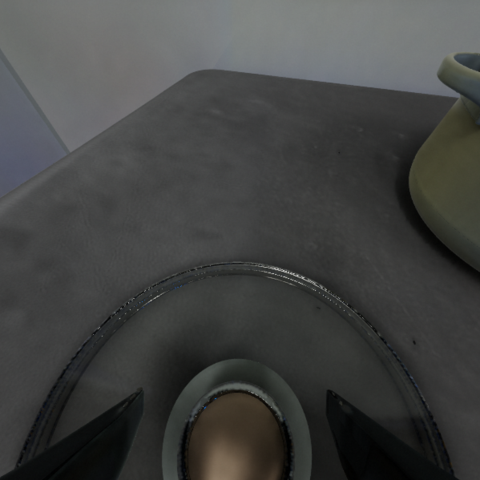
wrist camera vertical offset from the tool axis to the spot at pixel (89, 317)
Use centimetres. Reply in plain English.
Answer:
Roughly 0.4 centimetres up.
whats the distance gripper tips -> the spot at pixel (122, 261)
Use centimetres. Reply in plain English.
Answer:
The fingertips are 17.0 centimetres from the spot at pixel (122, 261).
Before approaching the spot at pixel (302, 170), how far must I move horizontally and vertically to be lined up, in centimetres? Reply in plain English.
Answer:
Translate 8.3 centimetres right and 15.8 centimetres up.
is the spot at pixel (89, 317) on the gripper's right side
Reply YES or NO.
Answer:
NO
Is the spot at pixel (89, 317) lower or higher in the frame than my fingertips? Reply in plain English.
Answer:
In the frame, the spot at pixel (89, 317) appears higher than the fingertips.
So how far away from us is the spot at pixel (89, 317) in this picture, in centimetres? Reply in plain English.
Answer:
About 17.4 centimetres.
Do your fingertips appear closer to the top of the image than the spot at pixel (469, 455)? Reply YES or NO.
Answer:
YES.
